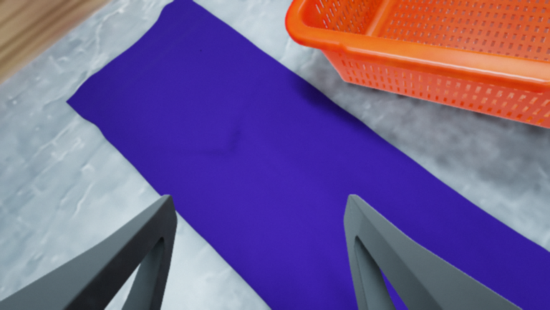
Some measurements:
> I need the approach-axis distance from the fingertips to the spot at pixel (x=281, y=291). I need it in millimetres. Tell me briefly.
Still 80 mm.
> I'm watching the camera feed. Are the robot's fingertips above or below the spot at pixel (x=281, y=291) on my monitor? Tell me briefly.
The robot's fingertips appear above the spot at pixel (x=281, y=291) in the image.
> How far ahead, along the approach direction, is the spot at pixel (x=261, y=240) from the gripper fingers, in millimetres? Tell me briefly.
120 mm or so.
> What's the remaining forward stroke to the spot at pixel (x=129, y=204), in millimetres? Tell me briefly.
I'd say 174 mm.
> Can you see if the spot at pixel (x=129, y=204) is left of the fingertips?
Yes
